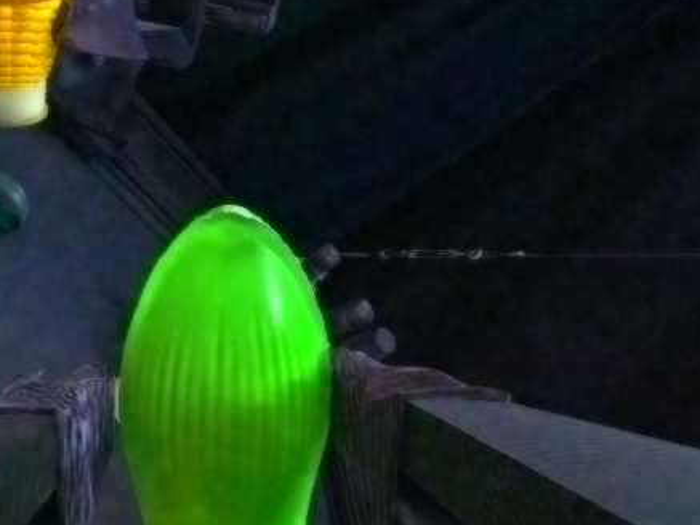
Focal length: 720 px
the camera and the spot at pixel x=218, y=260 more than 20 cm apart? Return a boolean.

false

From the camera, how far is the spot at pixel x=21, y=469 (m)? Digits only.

0.065

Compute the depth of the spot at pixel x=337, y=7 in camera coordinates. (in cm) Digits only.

79.9

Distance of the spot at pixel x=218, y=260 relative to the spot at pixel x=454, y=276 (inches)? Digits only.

27.9

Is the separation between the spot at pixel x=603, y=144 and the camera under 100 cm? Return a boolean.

true

